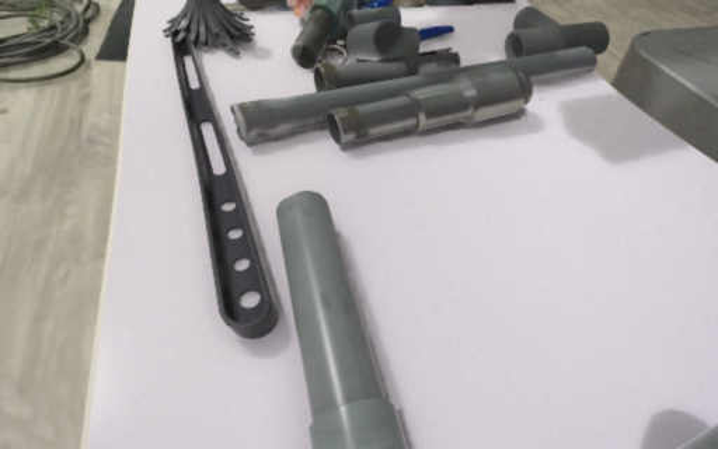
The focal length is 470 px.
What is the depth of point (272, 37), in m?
0.405
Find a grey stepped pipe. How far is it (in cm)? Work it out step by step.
Pixel: (457, 101)
Edges: (329, 130), (531, 82)
Size in the image = sqrt((531 - 329)**2 + (130 - 82)**2) = 208 px
Real size ~ 14.3 cm
Depth = focal length * real size / size in the image = 470 * 14.3 / 208 = 32.3 cm
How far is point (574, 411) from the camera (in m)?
0.189
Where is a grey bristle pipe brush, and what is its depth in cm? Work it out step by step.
Pixel: (205, 10)
Edges: (171, 19), (250, 30)
Size in the image = sqrt((250 - 171)**2 + (30 - 19)**2) = 80 px
Real size ~ 6.4 cm
Depth = focal length * real size / size in the image = 470 * 6.4 / 80 = 37.6 cm
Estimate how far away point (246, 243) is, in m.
0.236
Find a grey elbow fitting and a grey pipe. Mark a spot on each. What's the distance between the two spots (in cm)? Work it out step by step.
Grey elbow fitting: at (400, 41), depth ~ 33.8 cm
Grey pipe: at (342, 343), depth ~ 17.1 cm
Difference across the image ~ 18.0 cm
Depth difference = 33.8 - 17.1 = 16.7 cm
Distance = sqrt(difference across the image**2 + depth difference**2) = sqrt(18.0**2 + 16.7**2) = 24.6 cm
